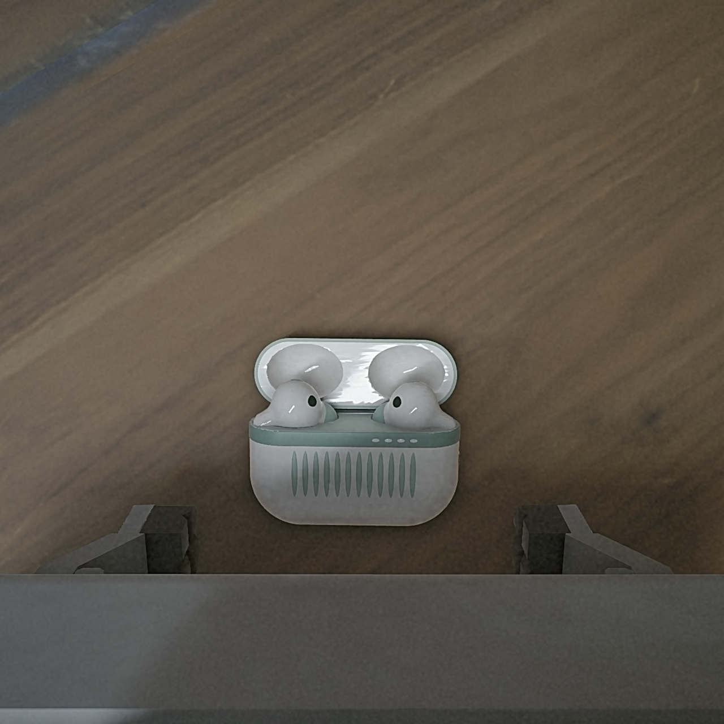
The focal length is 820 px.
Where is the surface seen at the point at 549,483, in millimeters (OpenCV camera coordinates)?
(57, 37, 251)

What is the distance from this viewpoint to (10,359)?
0.854ft

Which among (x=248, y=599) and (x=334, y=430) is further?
(x=334, y=430)

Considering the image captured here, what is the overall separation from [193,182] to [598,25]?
0.499ft

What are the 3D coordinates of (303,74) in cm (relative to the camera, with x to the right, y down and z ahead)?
(-2.0, -10.0, 28.4)

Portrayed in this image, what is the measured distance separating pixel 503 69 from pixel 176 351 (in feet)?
0.485

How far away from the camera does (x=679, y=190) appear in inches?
10.78

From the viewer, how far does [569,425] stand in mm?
255

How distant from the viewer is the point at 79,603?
141mm

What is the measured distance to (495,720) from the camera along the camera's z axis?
0.383 feet

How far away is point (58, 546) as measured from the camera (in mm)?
247

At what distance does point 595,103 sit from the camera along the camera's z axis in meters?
0.281

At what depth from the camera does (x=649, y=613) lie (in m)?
0.138

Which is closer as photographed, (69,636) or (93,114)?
(69,636)

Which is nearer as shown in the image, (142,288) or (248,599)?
(248,599)

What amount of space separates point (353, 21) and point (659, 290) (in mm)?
141

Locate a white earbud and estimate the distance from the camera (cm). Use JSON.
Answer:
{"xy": [417, 410], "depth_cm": 22.8}

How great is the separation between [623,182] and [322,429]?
0.441 ft
